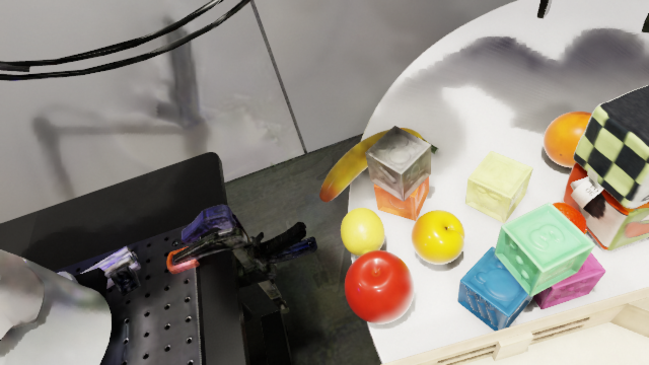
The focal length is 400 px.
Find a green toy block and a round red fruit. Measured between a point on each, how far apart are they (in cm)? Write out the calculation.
Green toy block: pixel (536, 263), depth: about 34.4 cm
Round red fruit: pixel (382, 292), depth: about 39.8 cm
Gap in the image plane: about 13.1 cm
Depth gap = 39.8 - 34.4 = 5.4 cm
Distance = sqrt(gap in the image plane^2 + depth gap^2) = sqrt(13.1^2 + 5.4^2) = 14.2 cm
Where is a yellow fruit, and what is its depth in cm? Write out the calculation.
Location: (436, 226)
Edges: (410, 237), (464, 237)
Size in the image = 464 - 410 = 54 px
Actual size: about 5.8 cm
Distance from the camera = focal length * actual size / size in the image = 400 * 5.8 / 54 = 43.0 cm
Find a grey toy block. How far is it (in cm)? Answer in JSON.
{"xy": [402, 174], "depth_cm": 43.6}
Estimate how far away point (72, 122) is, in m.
1.271
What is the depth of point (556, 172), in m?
0.521
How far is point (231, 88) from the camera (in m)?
1.344
